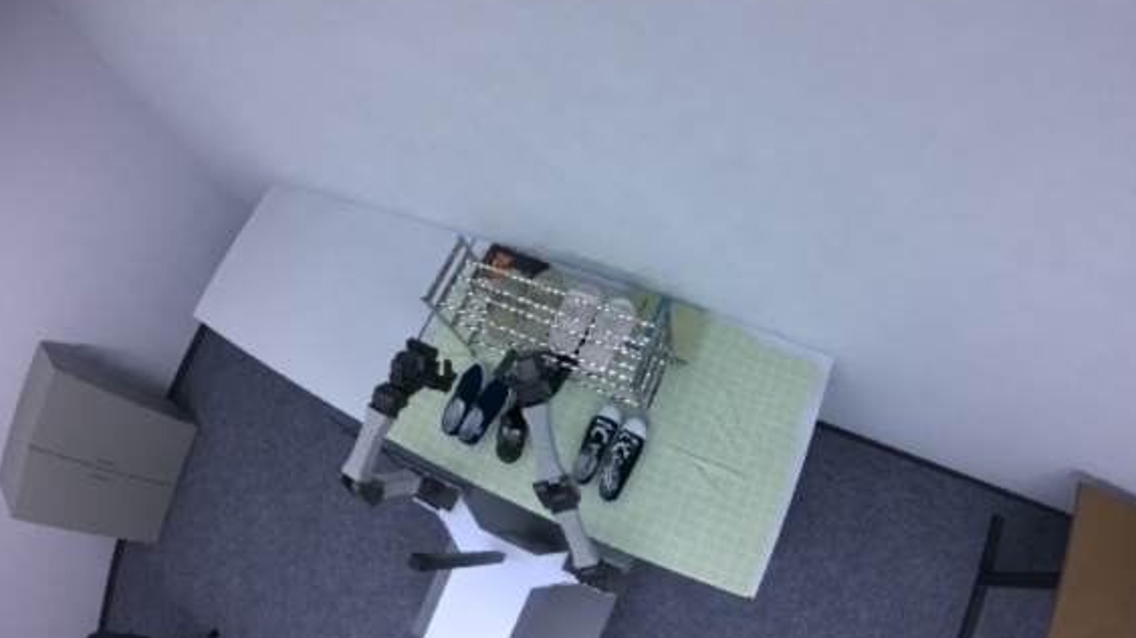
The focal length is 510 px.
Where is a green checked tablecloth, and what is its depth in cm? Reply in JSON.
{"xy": [731, 509], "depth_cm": 144.6}
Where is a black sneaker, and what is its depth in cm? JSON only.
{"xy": [513, 449], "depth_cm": 149.6}
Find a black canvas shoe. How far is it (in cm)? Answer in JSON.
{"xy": [602, 441], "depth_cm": 147.1}
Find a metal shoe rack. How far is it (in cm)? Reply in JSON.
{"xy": [668, 342], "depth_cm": 145.4}
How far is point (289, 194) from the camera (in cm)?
210.9
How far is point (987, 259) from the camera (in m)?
0.857
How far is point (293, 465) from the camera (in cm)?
240.8
